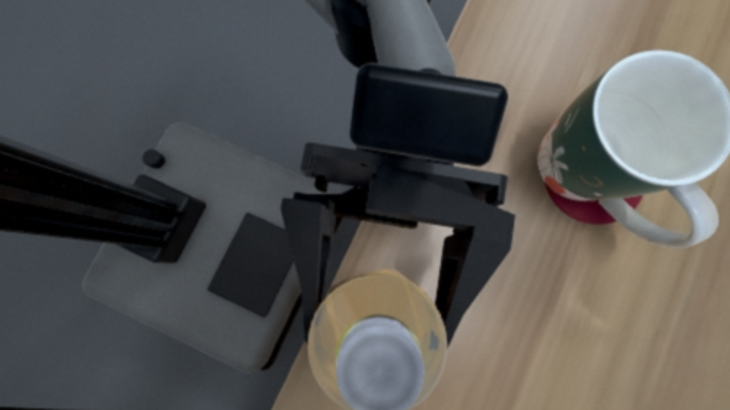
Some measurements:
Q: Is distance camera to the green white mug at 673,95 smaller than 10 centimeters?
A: No.
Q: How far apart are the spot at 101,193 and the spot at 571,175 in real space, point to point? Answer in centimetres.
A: 60.6
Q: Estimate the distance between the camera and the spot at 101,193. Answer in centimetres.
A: 53.1
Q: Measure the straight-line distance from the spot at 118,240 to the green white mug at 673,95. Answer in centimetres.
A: 73.7
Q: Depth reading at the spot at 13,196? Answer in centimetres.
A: 41.5
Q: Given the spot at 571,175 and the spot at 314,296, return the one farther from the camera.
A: spot at 571,175
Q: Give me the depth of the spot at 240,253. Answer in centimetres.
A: 81.0
